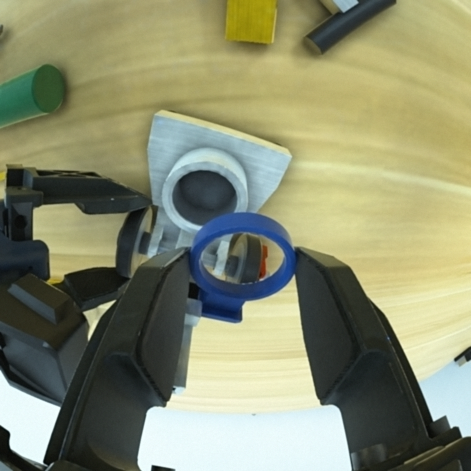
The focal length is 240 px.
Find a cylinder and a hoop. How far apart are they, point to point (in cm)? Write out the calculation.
Cylinder: pixel (43, 88), depth ≈ 8.0 cm
Hoop: pixel (225, 303), depth ≈ 9.5 cm
Offset across the image ≈ 14.5 cm
Depth offset = 9.5 - 8.0 = 1.5 cm
Straight-line distance = sqrt(offset across the image^2 + depth offset^2) = sqrt(14.5^2 + 1.5^2) = 14.6 cm
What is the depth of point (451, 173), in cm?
13.0
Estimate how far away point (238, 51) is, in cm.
9.6
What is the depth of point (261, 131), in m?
0.124
